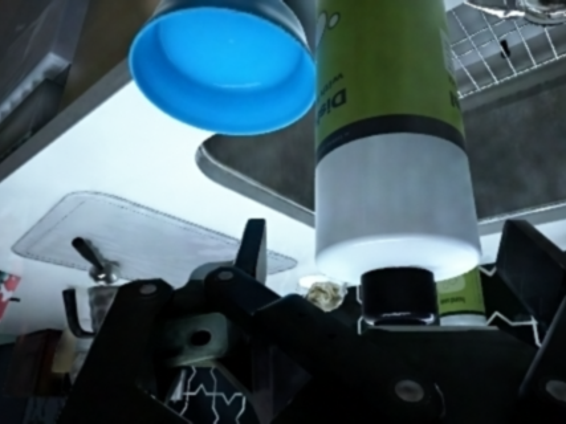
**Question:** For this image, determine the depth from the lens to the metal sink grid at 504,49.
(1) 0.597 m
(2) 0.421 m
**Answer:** 1

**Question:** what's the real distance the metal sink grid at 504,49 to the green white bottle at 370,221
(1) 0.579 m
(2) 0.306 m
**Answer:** 1

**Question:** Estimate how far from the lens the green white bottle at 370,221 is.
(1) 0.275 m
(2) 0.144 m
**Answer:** 2

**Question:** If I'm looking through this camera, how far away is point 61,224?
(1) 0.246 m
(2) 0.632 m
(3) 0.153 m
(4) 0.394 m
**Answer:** 2

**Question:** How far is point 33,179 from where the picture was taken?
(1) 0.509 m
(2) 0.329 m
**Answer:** 1

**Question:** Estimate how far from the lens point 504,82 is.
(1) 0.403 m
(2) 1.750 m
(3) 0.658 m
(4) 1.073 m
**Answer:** 3

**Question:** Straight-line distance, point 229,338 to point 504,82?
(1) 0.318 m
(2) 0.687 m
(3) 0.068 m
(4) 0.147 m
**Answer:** 2

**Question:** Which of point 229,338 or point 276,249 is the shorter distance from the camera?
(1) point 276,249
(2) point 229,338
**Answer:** 2

